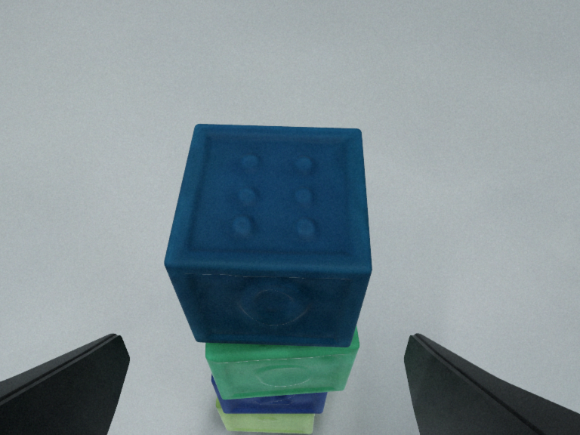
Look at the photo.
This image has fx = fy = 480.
depth margin the point at (x=485, y=245) over the green block at (x=258, y=374) - 20.0 centimeters
range to the blue block at (x=249, y=192) - 13.8 centimeters
the point at (x=65, y=388) vs the point at (x=338, y=411) farther - The point at (x=338, y=411)
the point at (x=85, y=194) to the point at (x=260, y=306) depth separation - 26.9 centimeters
the green block at (x=258, y=374) to the blue block at (x=249, y=192) straight line - 8.1 centimeters
measured depth of the point at (x=321, y=361) - 17.5 centimeters
the point at (x=201, y=328) z-depth - 15.4 centimeters
